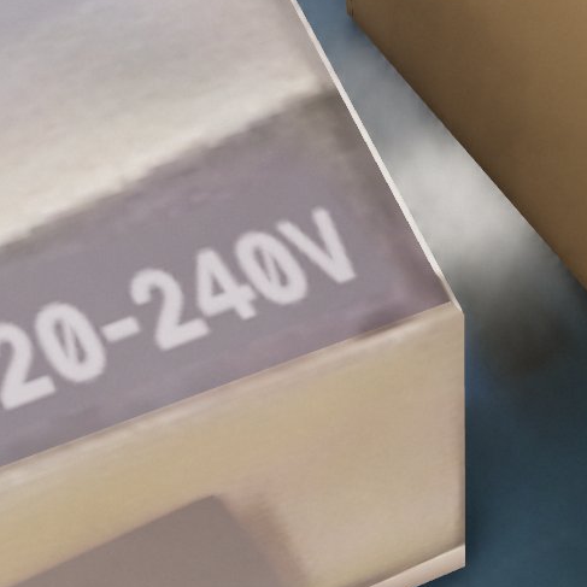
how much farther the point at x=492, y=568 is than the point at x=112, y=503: 3.8 inches
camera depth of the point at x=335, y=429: 4.9 inches
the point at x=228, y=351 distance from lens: 4.4 inches
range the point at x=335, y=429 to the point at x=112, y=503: 1.3 inches
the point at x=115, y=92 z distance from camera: 5.5 inches
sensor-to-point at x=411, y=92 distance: 12.3 inches
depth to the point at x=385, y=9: 12.0 inches
